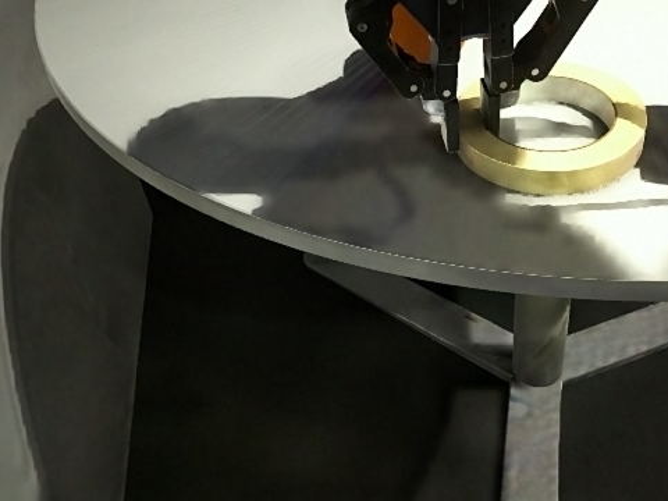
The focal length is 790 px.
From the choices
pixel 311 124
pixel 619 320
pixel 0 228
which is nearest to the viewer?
pixel 311 124

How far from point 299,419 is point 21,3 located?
0.70 m

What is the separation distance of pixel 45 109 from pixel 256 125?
2.175 feet

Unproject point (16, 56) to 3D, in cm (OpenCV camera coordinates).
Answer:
(-39.5, -24.2, 100.8)

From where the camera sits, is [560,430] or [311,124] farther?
[560,430]

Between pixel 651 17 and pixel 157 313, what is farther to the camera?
pixel 157 313

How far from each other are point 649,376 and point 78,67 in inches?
37.89

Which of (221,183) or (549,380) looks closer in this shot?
(221,183)

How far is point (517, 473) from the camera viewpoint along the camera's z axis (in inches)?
43.06

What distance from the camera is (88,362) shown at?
1.10m

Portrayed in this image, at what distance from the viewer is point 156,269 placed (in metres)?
1.50

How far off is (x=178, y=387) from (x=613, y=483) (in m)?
0.68

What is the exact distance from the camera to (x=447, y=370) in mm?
1255

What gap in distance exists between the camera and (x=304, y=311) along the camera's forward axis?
4.541ft

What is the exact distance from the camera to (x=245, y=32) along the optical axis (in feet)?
2.02

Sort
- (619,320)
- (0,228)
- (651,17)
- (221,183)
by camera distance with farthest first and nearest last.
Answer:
(619,320) → (0,228) → (651,17) → (221,183)

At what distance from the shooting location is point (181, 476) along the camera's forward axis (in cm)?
117.8

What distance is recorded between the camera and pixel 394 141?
0.49m

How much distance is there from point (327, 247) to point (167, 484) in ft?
2.77

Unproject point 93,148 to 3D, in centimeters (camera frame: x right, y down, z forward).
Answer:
(-38.0, -16.2, 127.6)

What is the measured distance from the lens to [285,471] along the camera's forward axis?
1.16 m

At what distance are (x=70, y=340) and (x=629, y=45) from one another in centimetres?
78.6

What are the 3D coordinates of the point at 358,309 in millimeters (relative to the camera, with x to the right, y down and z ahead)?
(42, 103, 1371)
